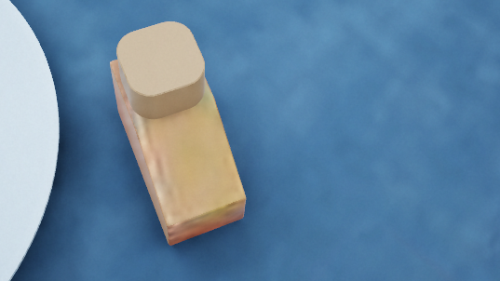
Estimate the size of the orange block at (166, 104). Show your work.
Physical size ~ 8.0 cm
Opposite edges: (143, 27), (206, 232)
Apparent size = sqrt((206 - 143)**2 + (232 - 27)**2) = 214 px
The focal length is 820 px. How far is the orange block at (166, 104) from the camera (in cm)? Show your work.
Distance = focal length * physical size / apparent size = 820 * 8.0 / 214 = 30.7 cm
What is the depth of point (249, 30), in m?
0.364
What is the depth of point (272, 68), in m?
0.355
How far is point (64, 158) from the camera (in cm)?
32.6
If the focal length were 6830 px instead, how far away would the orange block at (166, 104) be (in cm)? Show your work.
Distance = focal length * physical size / apparent size = 6830 * 8.0 / 214 = 255.3 cm
